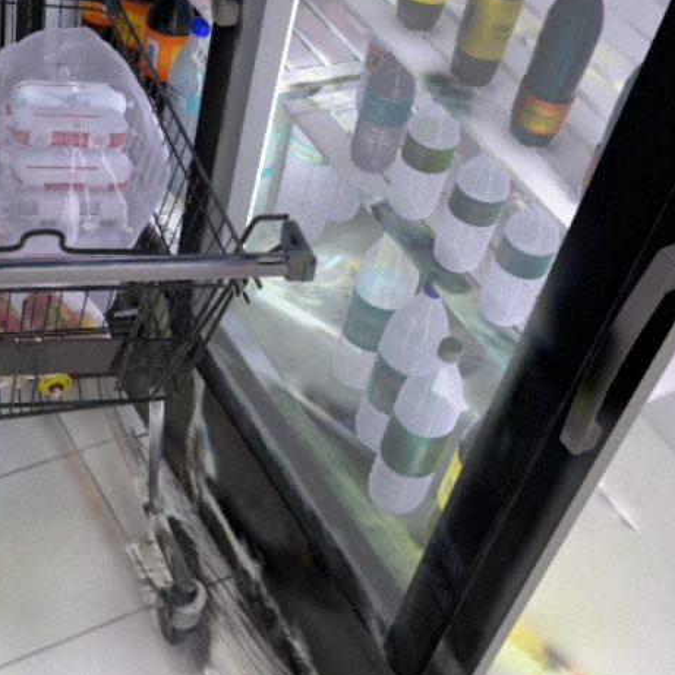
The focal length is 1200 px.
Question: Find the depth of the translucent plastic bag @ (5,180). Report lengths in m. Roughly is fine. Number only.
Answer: 1.7

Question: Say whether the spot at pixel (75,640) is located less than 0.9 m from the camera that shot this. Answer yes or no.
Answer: no

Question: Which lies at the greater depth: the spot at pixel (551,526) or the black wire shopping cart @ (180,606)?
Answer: black wire shopping cart @ (180,606)

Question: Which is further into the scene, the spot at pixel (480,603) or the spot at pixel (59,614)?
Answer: spot at pixel (59,614)

